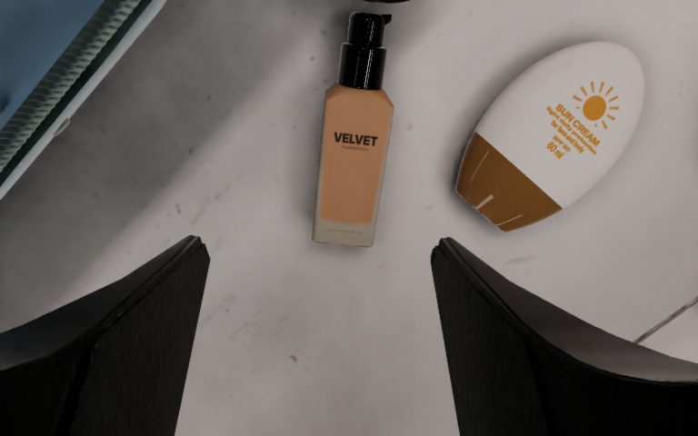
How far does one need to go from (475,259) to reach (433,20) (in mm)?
148

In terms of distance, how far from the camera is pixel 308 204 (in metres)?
0.266

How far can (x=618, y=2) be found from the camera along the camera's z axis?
0.783ft

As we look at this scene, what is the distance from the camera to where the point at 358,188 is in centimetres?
23.5

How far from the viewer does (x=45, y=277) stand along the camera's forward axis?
0.274 metres

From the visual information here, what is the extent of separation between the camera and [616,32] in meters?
0.243

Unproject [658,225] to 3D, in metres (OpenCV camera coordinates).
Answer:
(0.155, 0.004, 0.276)

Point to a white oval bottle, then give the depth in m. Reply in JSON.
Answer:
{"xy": [553, 118], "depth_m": 0.231}

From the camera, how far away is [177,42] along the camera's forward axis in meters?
0.238

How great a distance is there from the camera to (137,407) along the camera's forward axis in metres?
0.102

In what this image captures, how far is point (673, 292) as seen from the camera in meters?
0.290

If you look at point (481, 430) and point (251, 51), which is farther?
point (251, 51)

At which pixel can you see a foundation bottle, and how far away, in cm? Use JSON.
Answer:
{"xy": [356, 192], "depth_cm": 23.5}

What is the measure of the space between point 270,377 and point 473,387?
0.664 ft

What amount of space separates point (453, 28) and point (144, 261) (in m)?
0.184

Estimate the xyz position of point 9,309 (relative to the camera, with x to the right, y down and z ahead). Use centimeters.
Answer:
(-17.3, 4.6, 28.0)

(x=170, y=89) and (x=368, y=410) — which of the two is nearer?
(x=170, y=89)

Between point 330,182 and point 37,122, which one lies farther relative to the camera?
point 330,182

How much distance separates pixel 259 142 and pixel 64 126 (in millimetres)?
82
